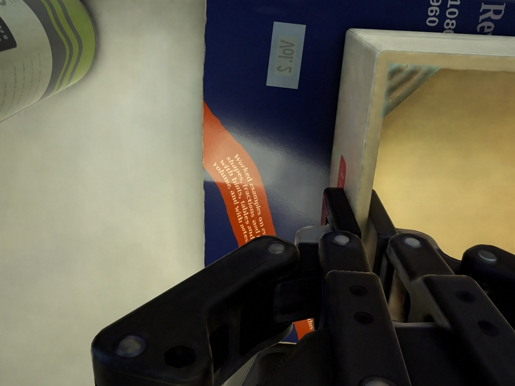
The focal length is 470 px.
What depth would a depth sensor at the camera report for pixel (x=288, y=91)? Round it. Reply in plain English. From the lens, pixel (x=288, y=91) is about 19 centimeters away.
What depth would a depth sensor at the camera report for pixel (x=211, y=245)? Round it. Reply in plain English. From the lens, pixel (x=211, y=245) is about 22 centimeters away.
What depth would a depth sensor at the camera report for pixel (x=224, y=67)? Round it. Reply in plain English. From the lens, pixel (x=224, y=67) is about 19 centimeters away.
Q: lateral offset of pixel (x=288, y=91) from the end effector's fingertips. Round it. Reply in plain English. Compared with the fingertips, pixel (x=288, y=91) sits off to the side by 2 centimeters to the left.
How far sideways must you move the gripper to be aligned with pixel (x=211, y=245)? Round it. Reply in plain English. The left/right gap between the gripper fingers and pixel (x=211, y=245) measures 6 centimeters to the left.
So is pixel (x=224, y=67) left of the fingers, or right of them? Reply in plain English. To center on pixel (x=224, y=67), the arm must translate left.
how much up/down does the arm need to go, in the gripper's own frame, to face pixel (x=288, y=91) straight on
Round it. Reply in plain English. In the tool frame, the up-or-down offset from the tool line to pixel (x=288, y=91) is 4 centimeters up.
